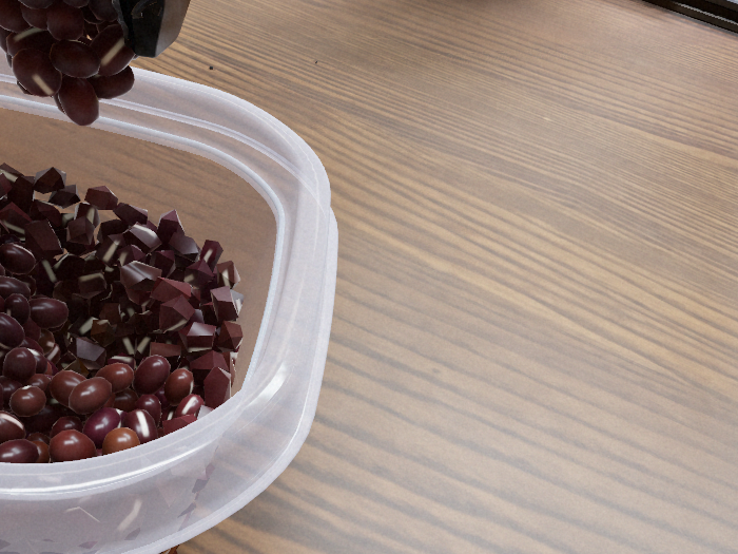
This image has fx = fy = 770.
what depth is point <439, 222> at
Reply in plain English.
Its depth is about 11.3 inches.
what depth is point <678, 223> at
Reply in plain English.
Its depth is about 12.6 inches.
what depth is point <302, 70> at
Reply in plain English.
Its depth is about 14.1 inches.
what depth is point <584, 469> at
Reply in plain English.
Its depth is about 8.3 inches.
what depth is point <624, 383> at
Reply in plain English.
Its depth is about 9.5 inches.
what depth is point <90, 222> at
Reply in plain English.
Its depth is about 7.0 inches.
